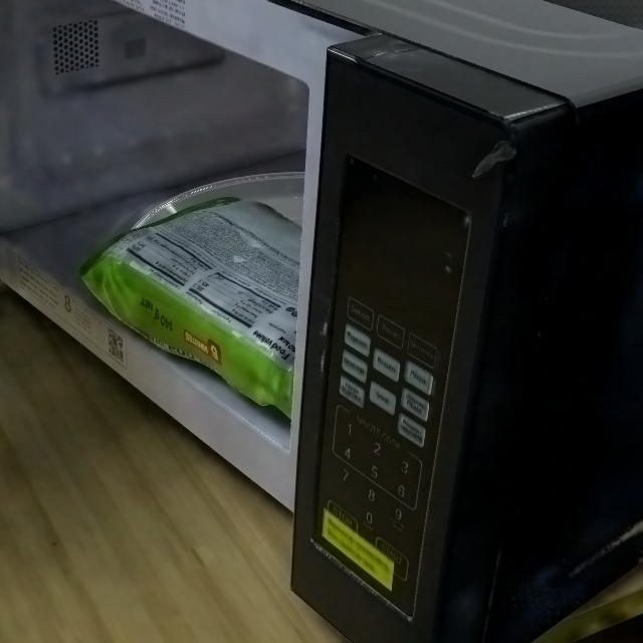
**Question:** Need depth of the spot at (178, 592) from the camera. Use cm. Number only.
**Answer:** 50.9

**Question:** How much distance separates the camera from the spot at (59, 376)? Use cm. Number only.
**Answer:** 65.2

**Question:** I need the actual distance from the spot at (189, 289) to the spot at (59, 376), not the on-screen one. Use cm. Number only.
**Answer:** 13.4

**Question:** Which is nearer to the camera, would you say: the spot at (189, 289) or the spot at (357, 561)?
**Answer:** spot at (357, 561)

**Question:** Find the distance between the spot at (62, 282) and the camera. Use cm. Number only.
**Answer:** 64.5

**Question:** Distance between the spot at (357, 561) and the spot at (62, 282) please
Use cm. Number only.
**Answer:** 27.8

